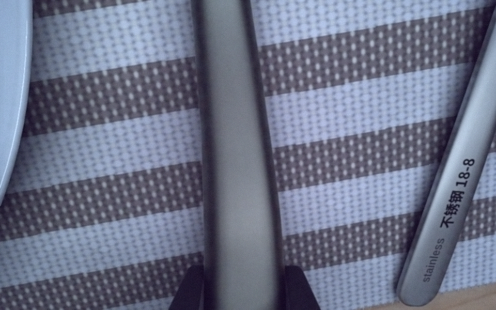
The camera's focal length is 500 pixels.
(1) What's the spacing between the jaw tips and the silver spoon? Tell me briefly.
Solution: That's about 5.4 centimetres.
